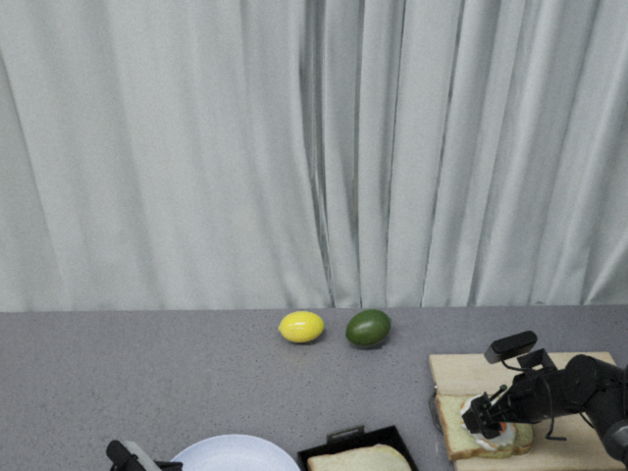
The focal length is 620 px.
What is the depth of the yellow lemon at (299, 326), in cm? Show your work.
Real size ~ 8.4 cm
Opposite edges: (278, 326), (324, 326)
Size in pixels = 324 - 278 = 46 px
Distance from the camera = focal length * real size / size in pixels = 620 * 8.4 / 46 = 113.2 cm
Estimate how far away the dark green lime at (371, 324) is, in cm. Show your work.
Real size ~ 8.2 cm
Opposite edges: (352, 344), (384, 312)
Size in pixels = sqrt((384 - 352)**2 + (344 - 312)**2) = 45 px
Distance from the camera = focal length * real size / size in pixels = 620 * 8.2 / 45 = 113.0 cm
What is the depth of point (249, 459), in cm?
92.5
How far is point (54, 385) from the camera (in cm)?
105.0
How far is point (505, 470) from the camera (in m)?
0.903
